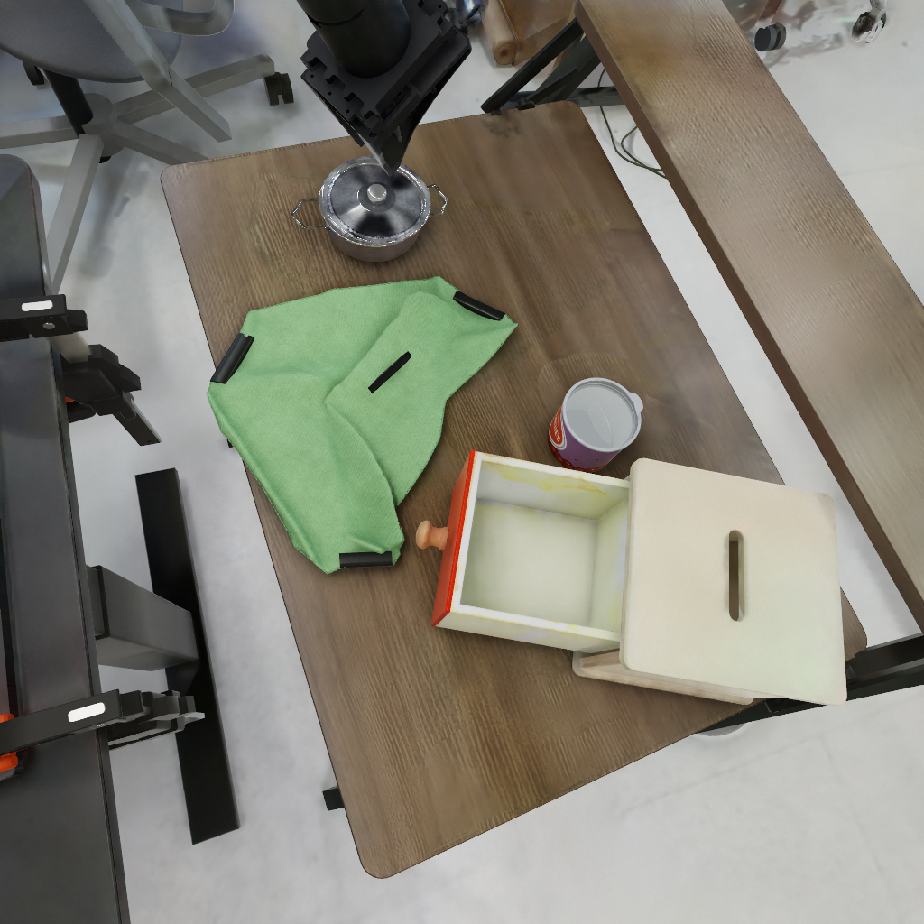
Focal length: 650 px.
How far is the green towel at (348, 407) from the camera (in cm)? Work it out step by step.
Actual size ≈ 19.5 cm
Edges: (230, 346), (433, 451)
Size in pixels = sqrt((433 - 230)^2 + (451 - 346)^2) = 229 px
Depth = focal length * actual size / size in pixels = 650 * 19.5 / 229 = 55.3 cm
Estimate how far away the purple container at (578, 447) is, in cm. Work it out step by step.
Actual size ≈ 5.8 cm
Edges: (549, 425), (603, 466)
Size in pixels = sqrt((603 - 549)^2 + (466 - 425)^2) = 68 px
Depth = focal length * actual size / size in pixels = 650 * 5.8 / 68 = 55.4 cm
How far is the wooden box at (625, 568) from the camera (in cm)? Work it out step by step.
Actual size ≈ 29.2 cm
Edges: (416, 532), (840, 607)
Size in pixels = sqrt((840 - 416)^2 + (607 - 532)^2) = 431 px
Depth = focal length * actual size / size in pixels = 650 * 29.2 / 431 = 44.0 cm
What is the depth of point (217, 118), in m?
1.03
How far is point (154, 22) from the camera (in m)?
0.89
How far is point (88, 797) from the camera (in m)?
0.38
